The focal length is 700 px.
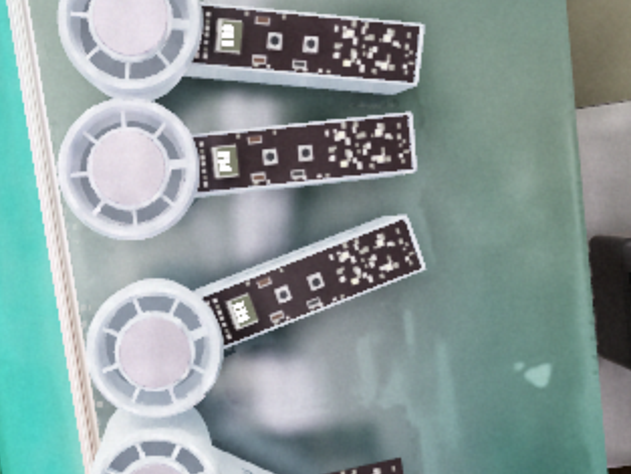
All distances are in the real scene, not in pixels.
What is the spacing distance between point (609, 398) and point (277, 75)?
0.80 metres

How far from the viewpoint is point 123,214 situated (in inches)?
11.63

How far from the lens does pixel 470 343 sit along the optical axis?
1.182 ft

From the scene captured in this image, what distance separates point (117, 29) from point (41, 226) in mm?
114

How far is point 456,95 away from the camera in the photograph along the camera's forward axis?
1.158 feet

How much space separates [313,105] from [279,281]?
9.1 cm

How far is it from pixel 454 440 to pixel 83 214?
0.22m

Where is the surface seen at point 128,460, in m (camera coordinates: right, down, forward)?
(-0.084, 0.101, 0.301)

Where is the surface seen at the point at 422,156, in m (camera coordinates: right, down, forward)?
(0.049, -0.038, 0.352)

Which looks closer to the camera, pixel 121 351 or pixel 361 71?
pixel 121 351

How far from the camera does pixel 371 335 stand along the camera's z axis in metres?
0.35

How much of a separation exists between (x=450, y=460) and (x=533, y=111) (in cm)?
17.5

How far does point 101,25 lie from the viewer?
267 millimetres

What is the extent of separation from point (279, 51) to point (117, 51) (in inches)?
2.77

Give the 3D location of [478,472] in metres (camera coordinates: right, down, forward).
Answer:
(0.080, 0.119, 0.364)

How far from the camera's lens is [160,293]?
27.9cm

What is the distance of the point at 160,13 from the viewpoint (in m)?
0.27

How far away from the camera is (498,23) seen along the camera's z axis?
354mm

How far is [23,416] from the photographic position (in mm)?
333
